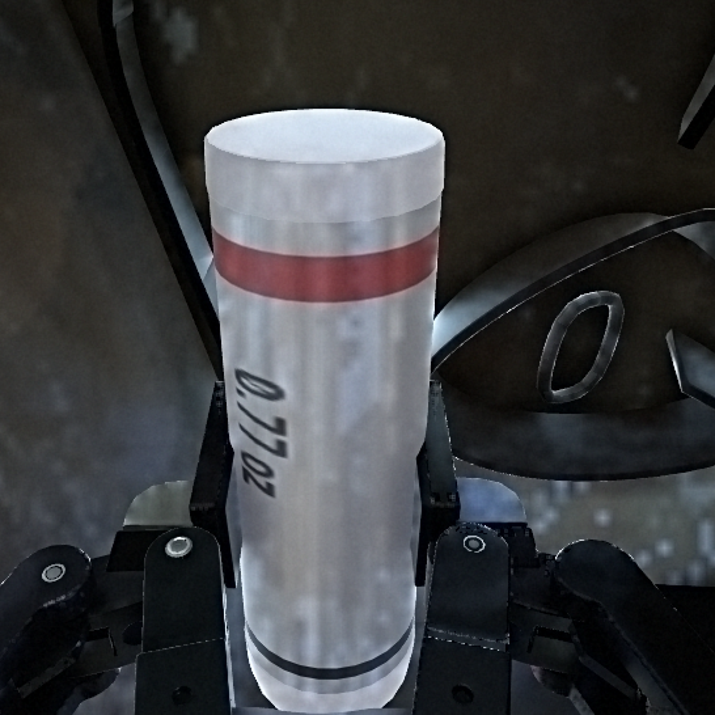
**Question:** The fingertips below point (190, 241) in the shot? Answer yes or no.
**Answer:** Yes.

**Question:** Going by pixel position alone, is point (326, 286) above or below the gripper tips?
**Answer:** Above.

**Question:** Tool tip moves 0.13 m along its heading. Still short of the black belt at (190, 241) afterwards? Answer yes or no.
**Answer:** No.

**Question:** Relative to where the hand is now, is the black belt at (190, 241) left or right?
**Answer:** Left.

